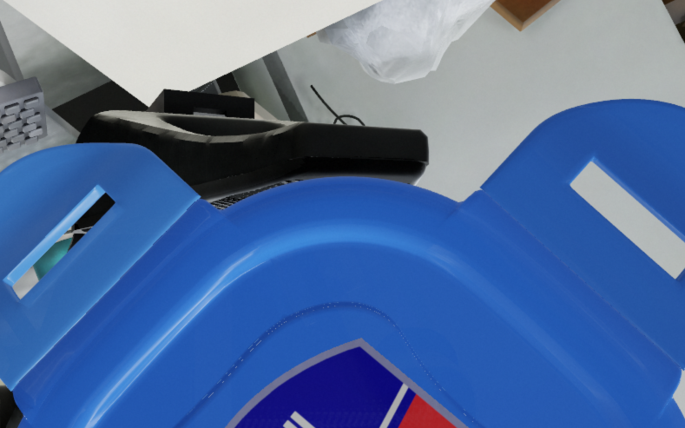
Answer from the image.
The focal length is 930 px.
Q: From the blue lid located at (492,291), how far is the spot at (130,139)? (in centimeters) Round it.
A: Approximately 8 centimeters.
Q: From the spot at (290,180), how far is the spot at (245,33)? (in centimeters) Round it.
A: Approximately 73 centimeters.
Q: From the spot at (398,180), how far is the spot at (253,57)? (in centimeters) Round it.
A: Approximately 79 centimeters.
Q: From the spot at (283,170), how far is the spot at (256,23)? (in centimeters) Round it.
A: Approximately 72 centimeters.
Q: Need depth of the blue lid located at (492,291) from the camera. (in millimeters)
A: Approximately 115 millimeters.
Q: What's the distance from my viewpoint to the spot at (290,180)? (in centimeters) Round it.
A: Approximately 13 centimeters.
